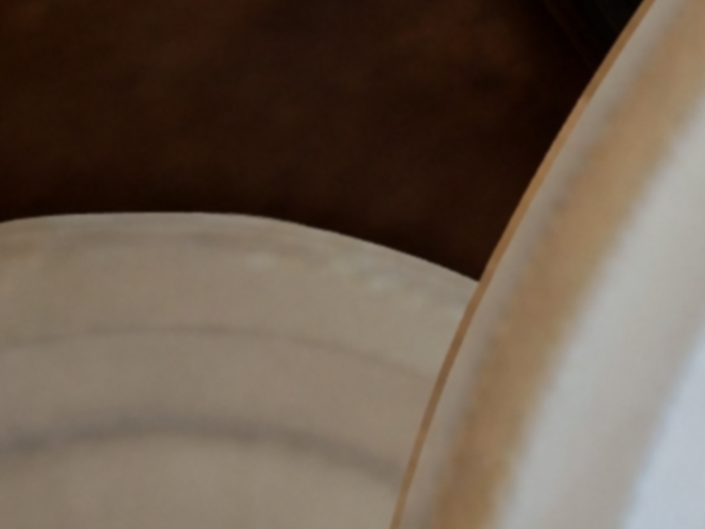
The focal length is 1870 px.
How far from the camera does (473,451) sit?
0.151 meters

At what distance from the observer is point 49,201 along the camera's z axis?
32.9cm

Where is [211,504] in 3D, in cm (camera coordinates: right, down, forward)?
(-2.4, 4.1, 32.5)

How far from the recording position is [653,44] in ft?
0.493

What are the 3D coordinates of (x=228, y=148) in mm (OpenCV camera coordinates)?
(-22, -20, 335)

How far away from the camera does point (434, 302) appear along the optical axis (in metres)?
0.315

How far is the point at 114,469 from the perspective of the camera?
0.321 metres

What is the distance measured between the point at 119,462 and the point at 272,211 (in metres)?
0.053

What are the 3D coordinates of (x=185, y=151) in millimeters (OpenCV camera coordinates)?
(-29, -20, 333)

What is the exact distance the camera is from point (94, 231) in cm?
30.6

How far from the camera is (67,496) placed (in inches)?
12.56

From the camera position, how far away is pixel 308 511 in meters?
0.328

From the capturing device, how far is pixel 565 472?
0.151 metres
